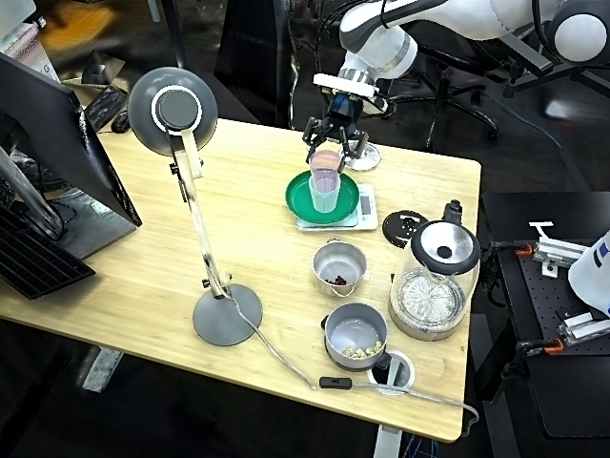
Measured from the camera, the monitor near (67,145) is 0.863 m away.
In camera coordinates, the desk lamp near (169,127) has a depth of 0.737 m.
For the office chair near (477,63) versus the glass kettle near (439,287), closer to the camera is the glass kettle.
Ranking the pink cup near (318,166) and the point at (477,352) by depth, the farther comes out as the point at (477,352).
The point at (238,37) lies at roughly 1.735 m from the camera.
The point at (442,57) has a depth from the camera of 2.108 m.
